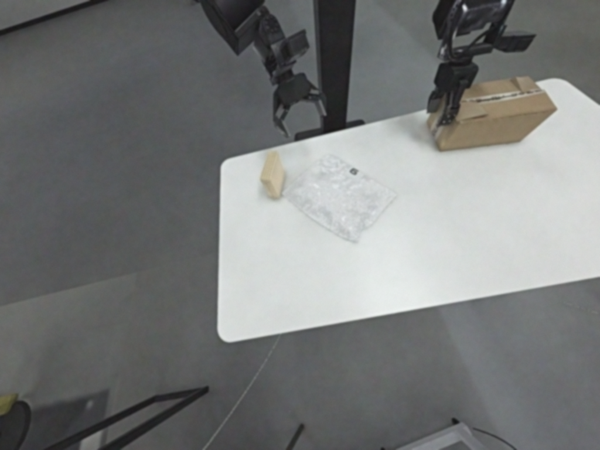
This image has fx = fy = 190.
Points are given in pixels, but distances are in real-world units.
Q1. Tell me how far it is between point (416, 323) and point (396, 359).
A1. 22.6 centimeters

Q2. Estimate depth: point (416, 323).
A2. 107.2 centimeters

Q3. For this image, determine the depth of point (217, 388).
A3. 108.5 centimeters

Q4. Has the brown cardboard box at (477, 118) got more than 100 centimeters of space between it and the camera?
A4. no

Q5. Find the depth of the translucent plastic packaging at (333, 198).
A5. 56.5 centimeters

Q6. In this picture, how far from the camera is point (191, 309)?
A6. 129.6 centimeters

